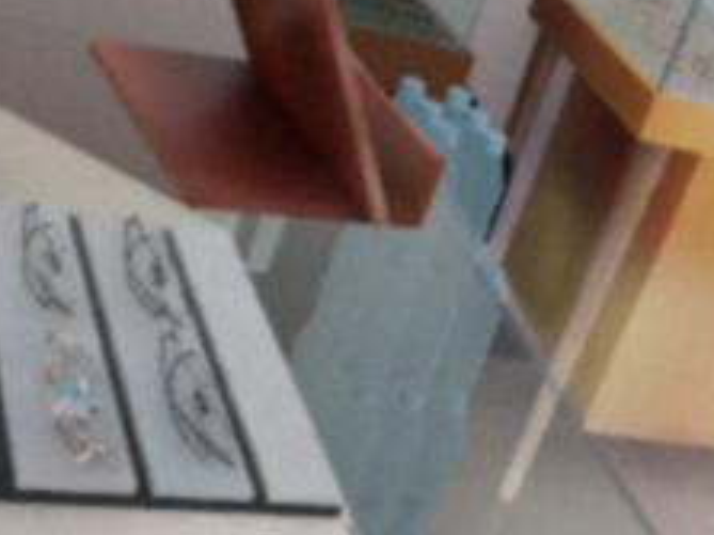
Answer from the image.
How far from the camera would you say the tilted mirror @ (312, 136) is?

The camera is 82.2 centimetres from the tilted mirror @ (312, 136).

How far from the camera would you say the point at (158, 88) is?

The camera is 82.7 centimetres from the point at (158, 88).

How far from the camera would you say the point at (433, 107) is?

The camera is 168.8 centimetres from the point at (433, 107).

